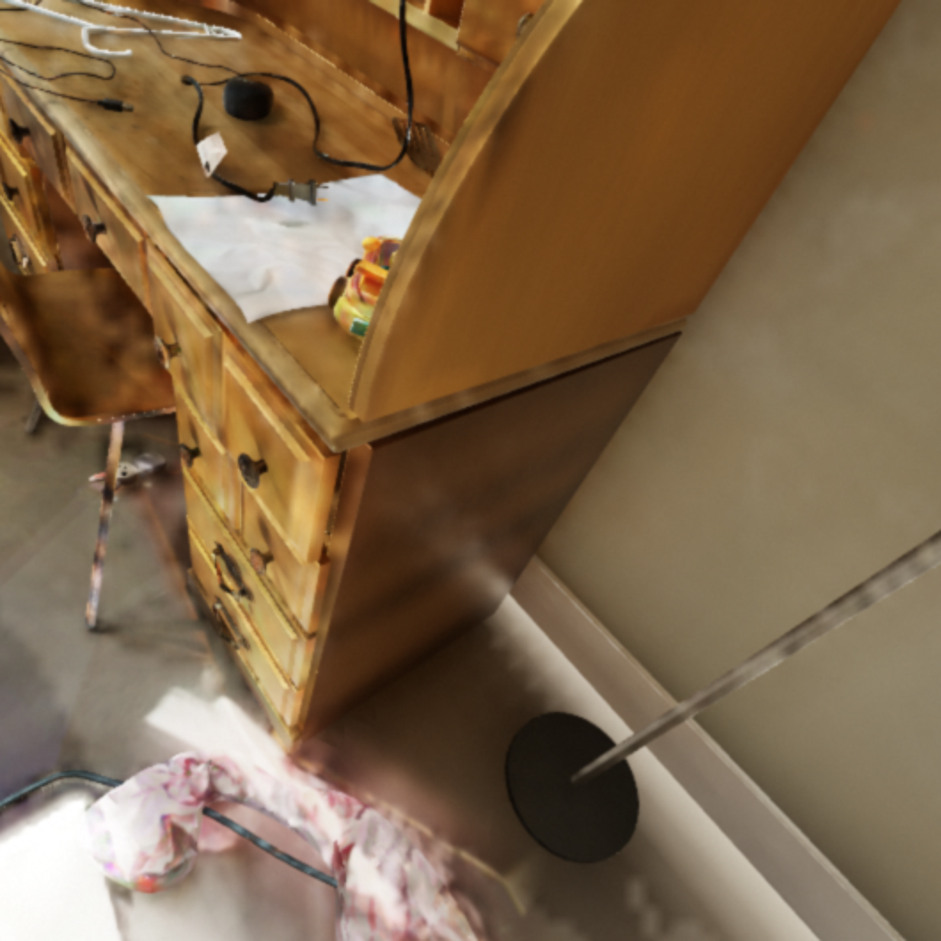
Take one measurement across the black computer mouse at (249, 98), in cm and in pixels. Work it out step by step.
Real span ≈ 6.8 cm
Edges: (221, 98), (273, 98)
Apparent span = 273 − 221 = 52 px
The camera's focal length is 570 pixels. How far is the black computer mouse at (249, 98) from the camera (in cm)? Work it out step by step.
Distance from the camera = focal length × real span ÷ apparent span = 570 × 6.8 ÷ 52 = 74.5 cm
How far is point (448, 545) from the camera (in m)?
0.716
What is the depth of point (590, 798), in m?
0.996
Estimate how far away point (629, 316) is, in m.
0.580
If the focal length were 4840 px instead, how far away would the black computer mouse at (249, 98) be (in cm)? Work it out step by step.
Distance from the camera = focal length × real span ÷ apparent span = 4840 × 6.8 ÷ 52 = 632.9 cm
